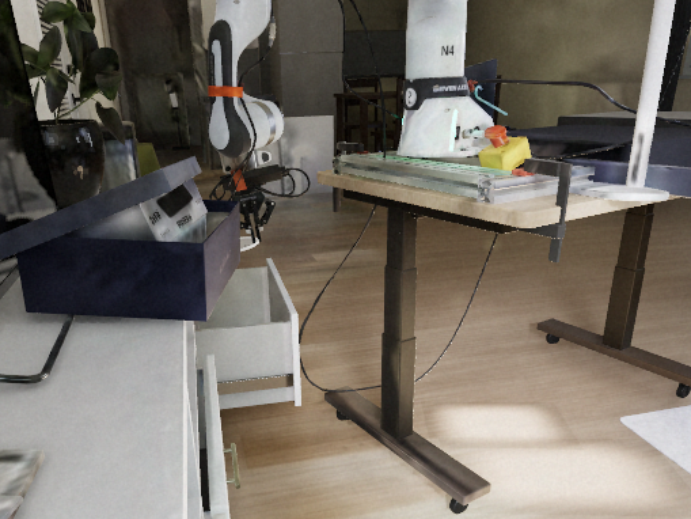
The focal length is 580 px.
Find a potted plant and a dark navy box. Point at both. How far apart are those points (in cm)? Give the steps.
Potted plant: at (79, 136), depth ≈ 134.6 cm
Dark navy box: at (50, 284), depth ≈ 83.0 cm
Gap in the image plane ≈ 41.1 cm
Depth gap = 134.6 − 83.0 = 51.6 cm
Distance = √(gap in the image plane² + depth gap²) = √(41.1² + 51.6²) = 66.0 cm
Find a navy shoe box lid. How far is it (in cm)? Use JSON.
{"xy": [53, 228], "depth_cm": 79.8}
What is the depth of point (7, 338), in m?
0.800
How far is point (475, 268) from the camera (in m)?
2.961
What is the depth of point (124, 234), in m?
0.818
